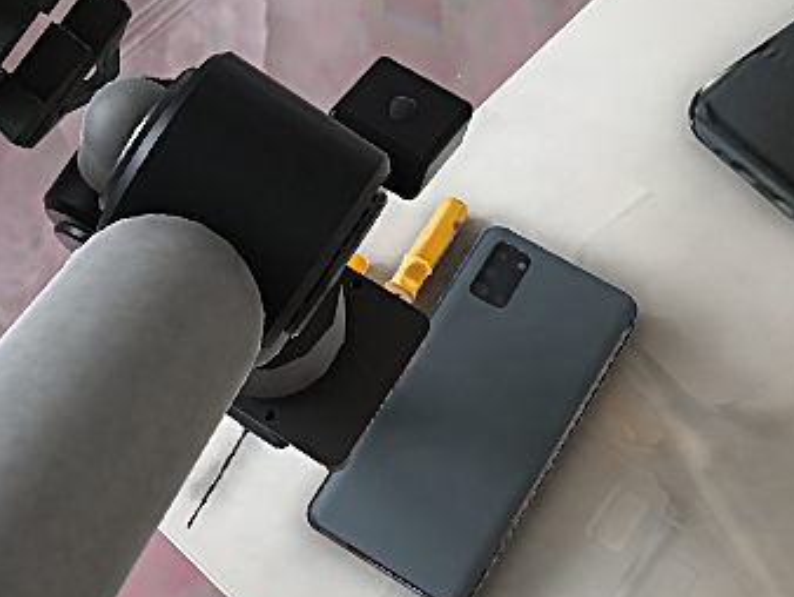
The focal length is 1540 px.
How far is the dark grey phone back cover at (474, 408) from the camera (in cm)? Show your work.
Physical size ~ 15.8 cm
Opposite edges: (382, 563), (565, 258)
Size in pixels = sqrt((565 - 382)**2 + (563 - 258)**2) = 356 px
Distance from the camera = focal length * physical size / size in pixels = 1540 * 15.8 / 356 = 68.3 cm
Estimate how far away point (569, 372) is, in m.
0.65
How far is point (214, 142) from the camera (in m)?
0.39
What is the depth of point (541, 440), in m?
0.64
